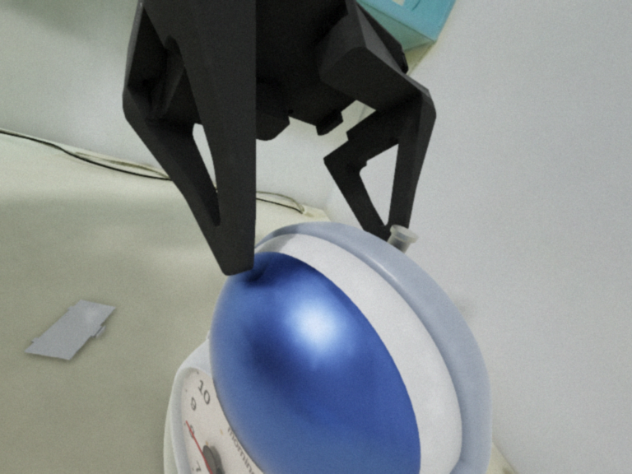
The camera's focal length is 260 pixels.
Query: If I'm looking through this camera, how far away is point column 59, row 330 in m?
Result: 0.187
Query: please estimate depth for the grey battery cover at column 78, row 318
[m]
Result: 0.202
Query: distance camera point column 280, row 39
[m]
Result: 0.108
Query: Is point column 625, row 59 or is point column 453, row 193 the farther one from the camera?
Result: point column 453, row 193
